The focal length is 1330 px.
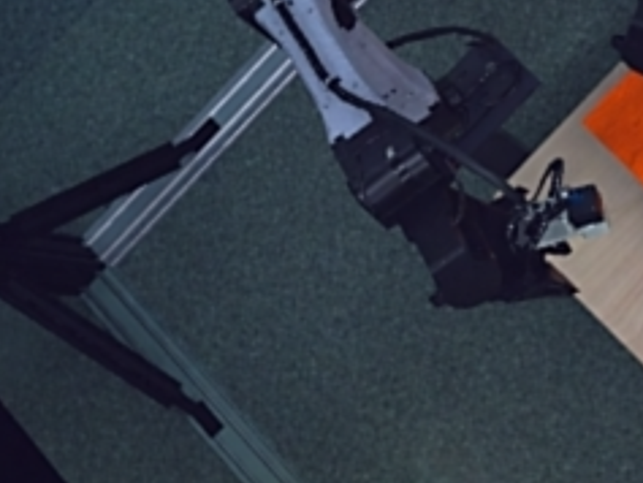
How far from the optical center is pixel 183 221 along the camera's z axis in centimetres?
249.9

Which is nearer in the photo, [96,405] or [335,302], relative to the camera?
[335,302]

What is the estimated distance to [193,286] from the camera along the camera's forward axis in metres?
2.479

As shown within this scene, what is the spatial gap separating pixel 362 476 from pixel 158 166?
2.141 ft

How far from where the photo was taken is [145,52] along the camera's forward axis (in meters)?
2.560

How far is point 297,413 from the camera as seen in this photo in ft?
7.820

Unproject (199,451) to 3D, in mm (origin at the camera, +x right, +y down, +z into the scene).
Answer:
(-214, 376, 2445)

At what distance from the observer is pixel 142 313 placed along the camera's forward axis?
8.166 ft

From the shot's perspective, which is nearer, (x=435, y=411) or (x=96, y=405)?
(x=435, y=411)

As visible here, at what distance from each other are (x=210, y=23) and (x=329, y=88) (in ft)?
4.535

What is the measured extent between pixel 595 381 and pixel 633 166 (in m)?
0.801

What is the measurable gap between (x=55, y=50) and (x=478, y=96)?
4.085 feet

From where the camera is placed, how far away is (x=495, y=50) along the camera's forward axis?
1625 mm

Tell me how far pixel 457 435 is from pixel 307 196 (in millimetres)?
506

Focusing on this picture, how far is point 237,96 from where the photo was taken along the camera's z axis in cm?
246.0

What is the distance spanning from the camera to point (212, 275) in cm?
246.7

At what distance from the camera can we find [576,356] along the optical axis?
7.248 feet

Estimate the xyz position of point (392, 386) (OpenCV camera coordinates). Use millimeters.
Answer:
(124, 253, 2324)

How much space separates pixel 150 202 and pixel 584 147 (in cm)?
111.5

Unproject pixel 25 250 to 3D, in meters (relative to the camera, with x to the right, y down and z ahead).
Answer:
(-0.486, 0.014, 2.300)
